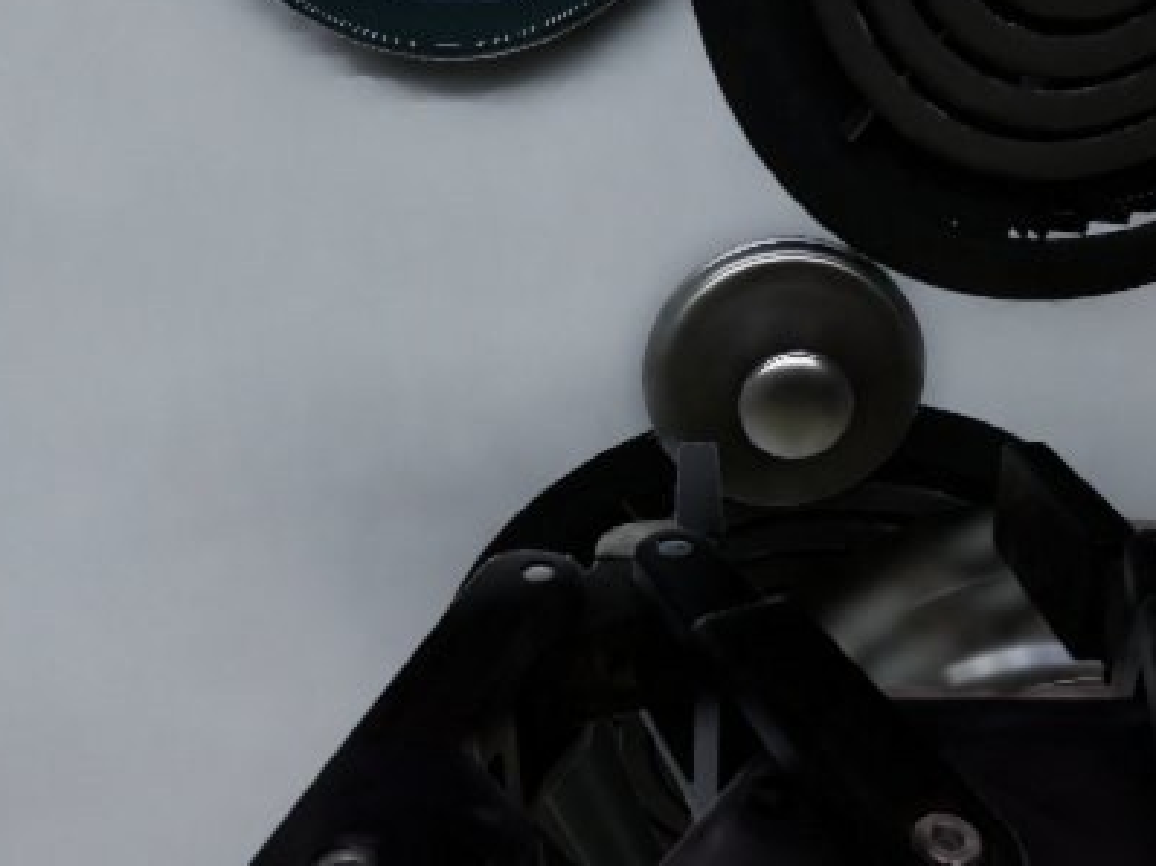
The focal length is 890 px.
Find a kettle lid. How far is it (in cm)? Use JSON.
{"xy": [782, 393], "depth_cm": 21.3}
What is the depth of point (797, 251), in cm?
22.1
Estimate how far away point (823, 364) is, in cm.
21.2
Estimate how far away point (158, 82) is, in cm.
21.0
